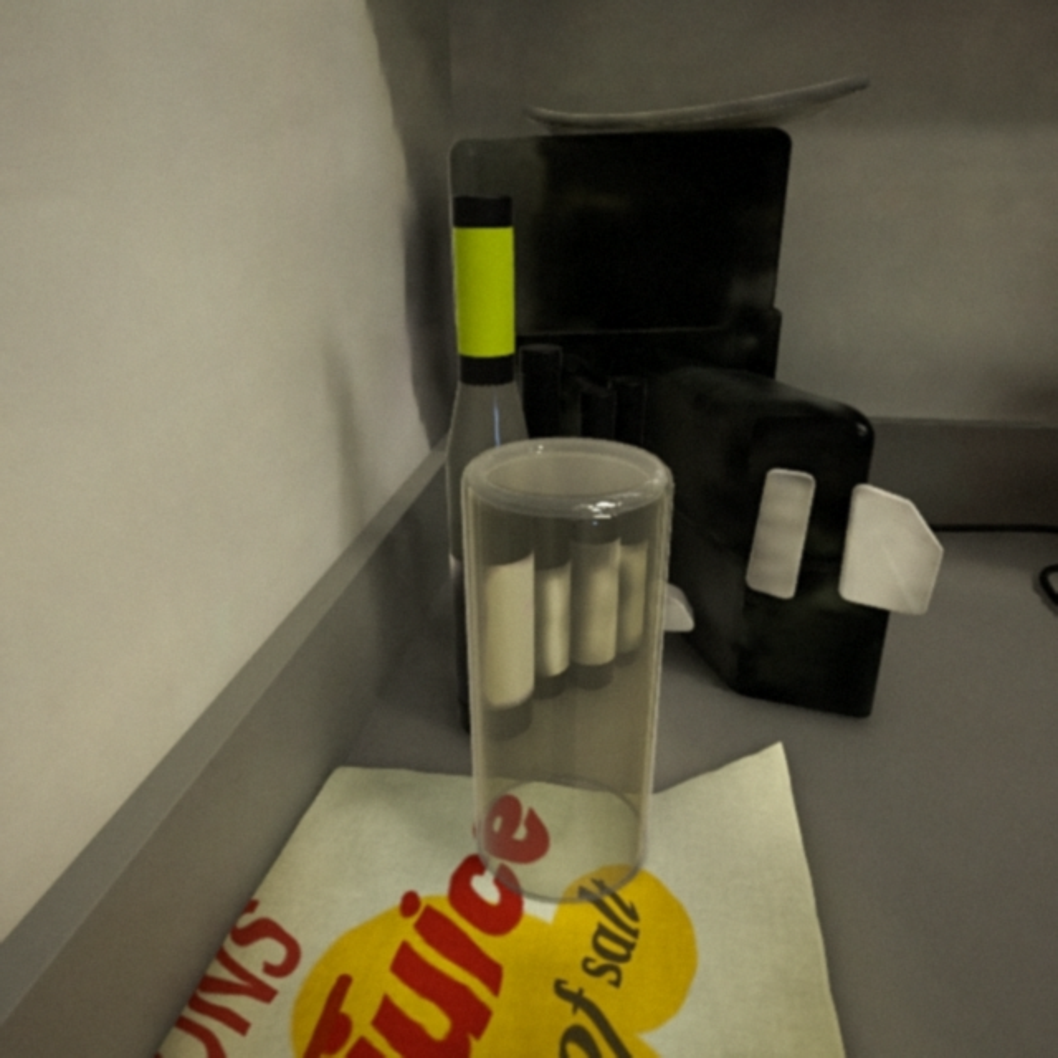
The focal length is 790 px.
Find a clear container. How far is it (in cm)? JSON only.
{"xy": [586, 647], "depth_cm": 29.1}
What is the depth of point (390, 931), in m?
0.33
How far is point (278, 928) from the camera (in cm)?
32.8
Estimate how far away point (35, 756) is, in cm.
24.1
